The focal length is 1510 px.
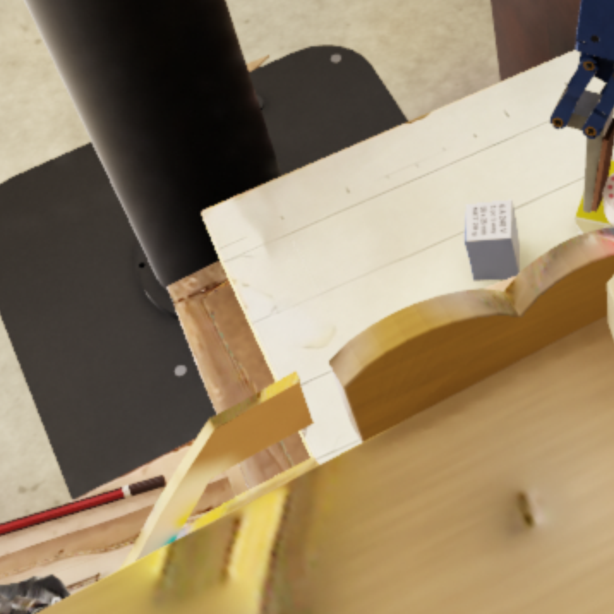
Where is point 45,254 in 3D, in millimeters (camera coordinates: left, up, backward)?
(281, 57, -1653)

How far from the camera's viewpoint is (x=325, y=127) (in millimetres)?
1680

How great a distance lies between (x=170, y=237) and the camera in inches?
57.62

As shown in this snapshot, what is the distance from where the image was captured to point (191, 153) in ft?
4.460

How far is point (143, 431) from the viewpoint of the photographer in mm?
1509

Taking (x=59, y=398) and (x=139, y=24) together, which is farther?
(x=59, y=398)

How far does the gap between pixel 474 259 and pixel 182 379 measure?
68.8cm

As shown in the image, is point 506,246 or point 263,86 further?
point 263,86

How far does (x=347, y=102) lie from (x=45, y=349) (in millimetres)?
430

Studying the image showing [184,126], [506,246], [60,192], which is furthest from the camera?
[60,192]

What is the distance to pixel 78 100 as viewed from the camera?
1.330 meters

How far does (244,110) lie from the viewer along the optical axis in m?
1.380

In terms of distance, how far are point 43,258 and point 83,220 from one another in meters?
0.060

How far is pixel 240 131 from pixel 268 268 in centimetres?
46.2

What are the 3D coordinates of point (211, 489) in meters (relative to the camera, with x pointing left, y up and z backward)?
(0.060, -0.115, -0.966)

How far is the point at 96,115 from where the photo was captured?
52.28 inches

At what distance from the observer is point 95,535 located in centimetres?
96.6
